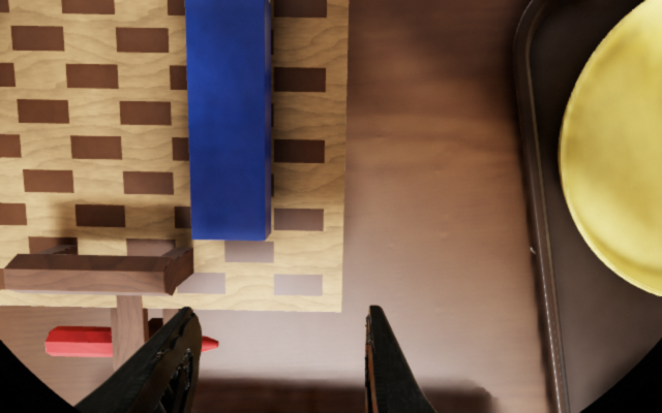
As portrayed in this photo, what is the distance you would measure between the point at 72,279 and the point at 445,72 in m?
0.218

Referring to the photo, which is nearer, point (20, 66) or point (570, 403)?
point (20, 66)

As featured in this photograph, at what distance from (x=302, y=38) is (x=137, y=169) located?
0.299 feet

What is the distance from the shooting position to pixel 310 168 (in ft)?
0.562

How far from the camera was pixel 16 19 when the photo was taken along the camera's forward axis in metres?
0.164

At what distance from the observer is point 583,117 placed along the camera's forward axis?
233 millimetres

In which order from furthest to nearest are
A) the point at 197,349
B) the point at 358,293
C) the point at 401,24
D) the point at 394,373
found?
the point at 358,293 > the point at 401,24 > the point at 197,349 > the point at 394,373

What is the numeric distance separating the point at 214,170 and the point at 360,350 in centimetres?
16.6

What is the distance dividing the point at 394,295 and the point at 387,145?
0.098 meters

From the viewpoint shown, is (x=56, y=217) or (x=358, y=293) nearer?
(x=56, y=217)

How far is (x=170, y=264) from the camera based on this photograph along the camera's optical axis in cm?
15.1

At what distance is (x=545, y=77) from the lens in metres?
0.235

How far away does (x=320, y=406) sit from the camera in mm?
267

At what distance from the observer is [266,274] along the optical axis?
0.177 metres

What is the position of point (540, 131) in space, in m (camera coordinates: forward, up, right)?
(0.239, 0.045, 0.127)

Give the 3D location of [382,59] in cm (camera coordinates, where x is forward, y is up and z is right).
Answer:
(23.8, 8.9, 3.1)

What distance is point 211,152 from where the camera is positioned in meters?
0.155
